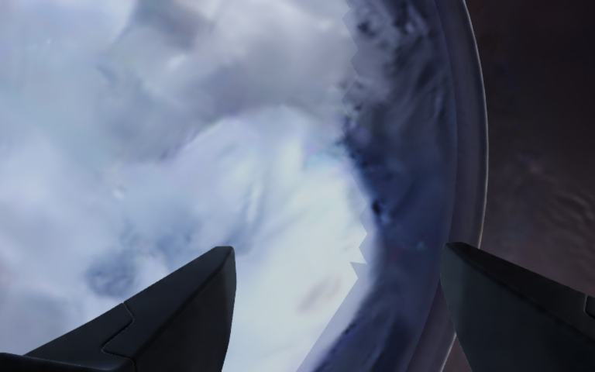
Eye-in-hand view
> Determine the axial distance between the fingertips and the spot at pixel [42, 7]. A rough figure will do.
The spot at pixel [42, 7]: 15 centimeters.
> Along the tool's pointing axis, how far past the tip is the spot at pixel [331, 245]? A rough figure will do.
10 centimeters.
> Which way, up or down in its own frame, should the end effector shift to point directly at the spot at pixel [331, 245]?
It's down in the gripper's frame.
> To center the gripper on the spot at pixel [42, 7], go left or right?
Should be left.
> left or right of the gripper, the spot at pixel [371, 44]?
right
